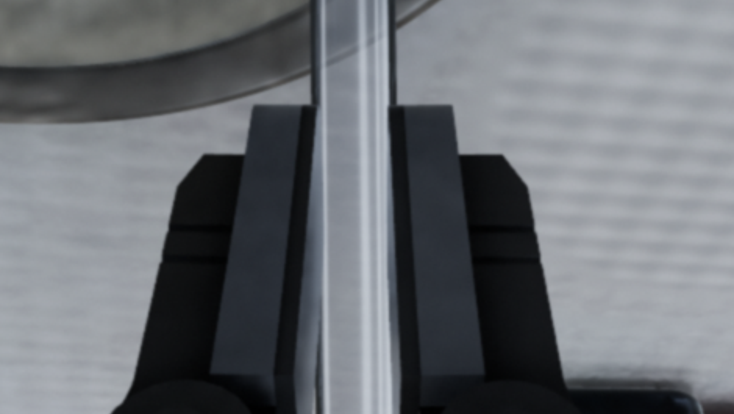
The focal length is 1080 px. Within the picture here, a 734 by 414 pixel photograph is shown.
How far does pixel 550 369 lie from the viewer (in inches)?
3.55

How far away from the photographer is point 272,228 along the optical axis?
0.317 feet

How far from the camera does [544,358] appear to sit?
0.091m

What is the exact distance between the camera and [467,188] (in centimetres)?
10.6

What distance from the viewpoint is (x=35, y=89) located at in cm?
13.4

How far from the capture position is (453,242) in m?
0.095

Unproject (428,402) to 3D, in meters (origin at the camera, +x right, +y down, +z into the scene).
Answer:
(0.005, 0.016, 0.087)

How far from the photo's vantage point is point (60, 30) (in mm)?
135

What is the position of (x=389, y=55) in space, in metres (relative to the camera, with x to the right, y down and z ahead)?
(0.002, -0.016, 0.114)

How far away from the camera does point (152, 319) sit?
3.72 inches

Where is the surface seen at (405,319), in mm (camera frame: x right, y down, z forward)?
(3, 9, 89)

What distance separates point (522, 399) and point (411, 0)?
0.059m

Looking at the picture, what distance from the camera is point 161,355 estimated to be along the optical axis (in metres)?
0.092
